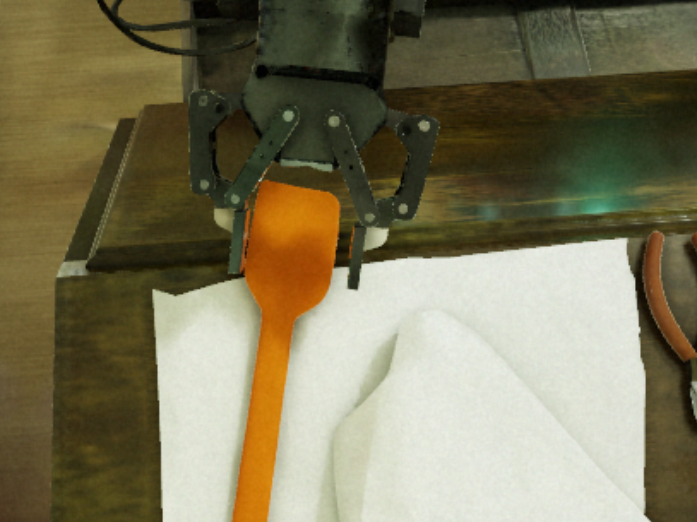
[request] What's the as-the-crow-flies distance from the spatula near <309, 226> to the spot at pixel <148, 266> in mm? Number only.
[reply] 108
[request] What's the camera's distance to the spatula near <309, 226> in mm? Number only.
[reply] 546
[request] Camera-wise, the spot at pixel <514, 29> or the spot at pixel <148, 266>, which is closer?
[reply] spot at pixel <148, 266>
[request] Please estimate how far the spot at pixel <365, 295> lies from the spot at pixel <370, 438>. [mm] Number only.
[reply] 97
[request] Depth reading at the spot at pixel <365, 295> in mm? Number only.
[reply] 543
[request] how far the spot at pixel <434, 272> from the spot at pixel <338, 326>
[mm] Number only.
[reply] 71
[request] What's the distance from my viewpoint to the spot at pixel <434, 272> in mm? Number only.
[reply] 551
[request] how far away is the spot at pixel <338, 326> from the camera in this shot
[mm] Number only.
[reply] 535
